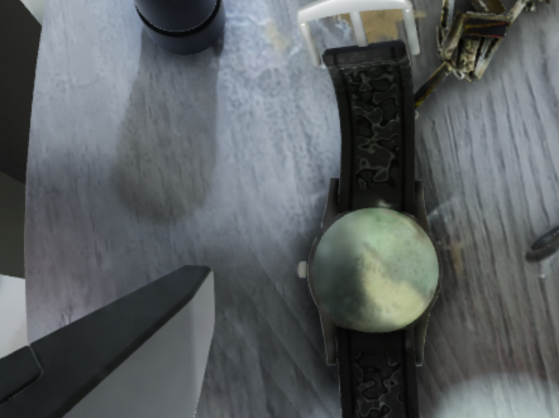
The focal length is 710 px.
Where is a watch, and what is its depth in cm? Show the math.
Location: (359, 288)
Edges: (298, 268), (442, 268)
Apparent span = 442 − 298 = 144 px
True span ≈ 4.6 cm
Distance = focal length × true span / apparent span = 710 × 4.6 / 144 = 22.7 cm
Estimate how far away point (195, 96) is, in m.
0.24
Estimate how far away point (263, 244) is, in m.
0.24
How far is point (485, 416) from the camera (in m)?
0.23
